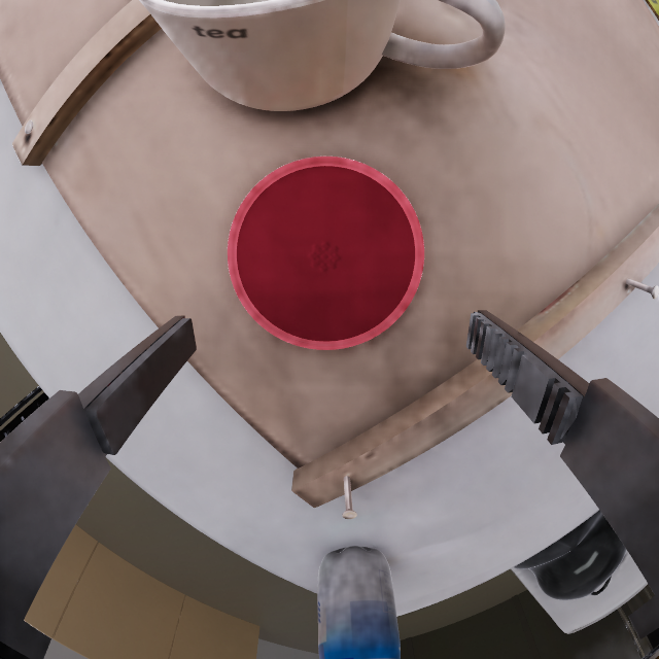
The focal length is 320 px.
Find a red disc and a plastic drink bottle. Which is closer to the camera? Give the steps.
Red disc: at (345, 244), depth ≈ 14.1 cm
Plastic drink bottle: at (357, 594), depth ≈ 18.5 cm
Comparison: 14.1 < 18.5
Closer to the camera: red disc
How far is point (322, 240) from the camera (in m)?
0.140
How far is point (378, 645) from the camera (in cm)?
14.5
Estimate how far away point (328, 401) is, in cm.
17.4
